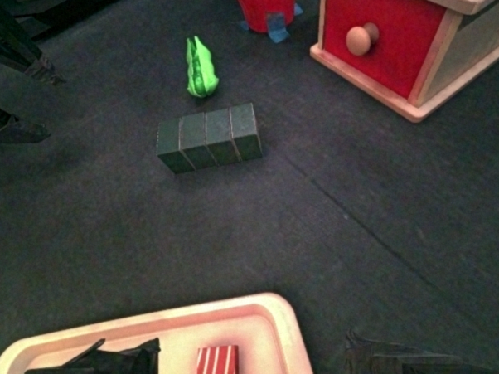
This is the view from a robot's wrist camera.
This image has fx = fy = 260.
> Along the hand's own axes, what displacement gets it to the surface at <191, 115>?
Left by 6.2 centimeters, up by 11.1 centimeters, forward by 16.5 centimeters.
> Is the green block at <167, 152> on the left or right of the gripper as seen in the photo?
Left.
> To get my fingers lined up with the surface at <373, 221>, which way and how far do I move sideways?
Right by 9.1 centimeters.
> The surface at <120, 205> — left of the gripper or not? (yes/no)
Yes.
> What's the approach-axis offset to the green block at <167, 152> from the fingertips?
14.8 centimeters.
> Give the along-axis distance from the fingertip plane to the surface at <373, 221>.
13.2 centimeters.
> Vertical misalignment, gripper frame, to the green block at <167, 152>: how much and which way?
Up by 7.5 centimeters.
